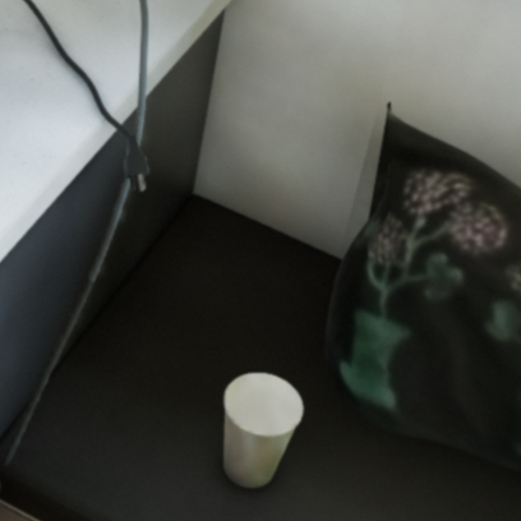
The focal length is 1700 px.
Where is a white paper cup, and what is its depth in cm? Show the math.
Pixel: (263, 445)
Opposite edges: (263, 373), (263, 486)
Size in the image = 486 − 373 = 113 px
Actual size ≈ 13.3 cm
Depth = focal length × actual size ÷ size in the image = 1700 × 13.3 ÷ 113 = 200.1 cm
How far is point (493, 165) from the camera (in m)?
2.02
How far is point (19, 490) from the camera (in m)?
1.95
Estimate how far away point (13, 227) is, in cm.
170.1
